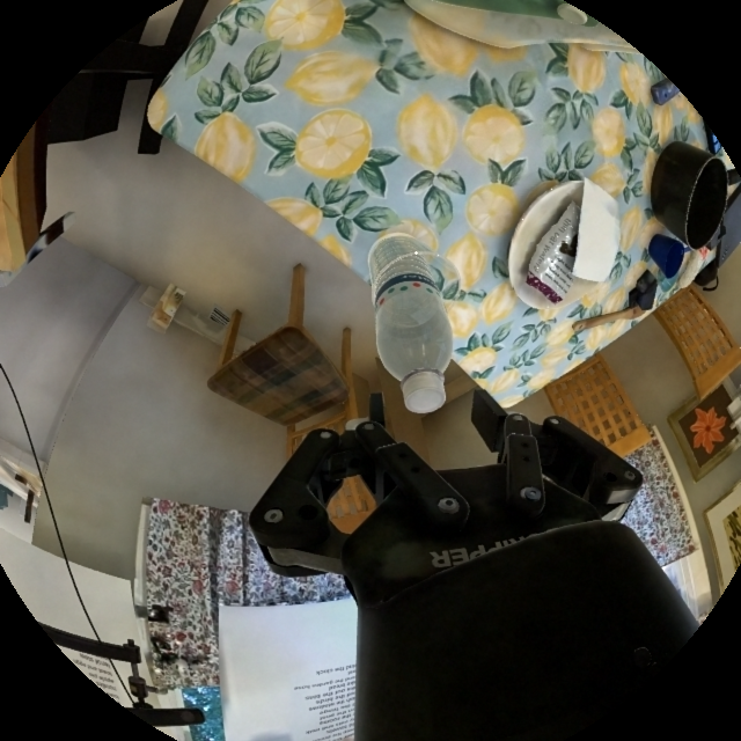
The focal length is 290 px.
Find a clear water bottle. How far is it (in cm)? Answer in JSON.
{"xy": [409, 328], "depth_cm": 20.3}
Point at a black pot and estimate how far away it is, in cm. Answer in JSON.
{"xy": [653, 208], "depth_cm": 26.2}
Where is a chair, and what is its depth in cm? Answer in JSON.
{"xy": [288, 393], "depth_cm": 99.5}
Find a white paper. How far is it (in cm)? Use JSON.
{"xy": [599, 244], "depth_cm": 27.7}
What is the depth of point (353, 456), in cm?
11.7
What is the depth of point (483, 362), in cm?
53.6
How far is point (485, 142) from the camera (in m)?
0.233
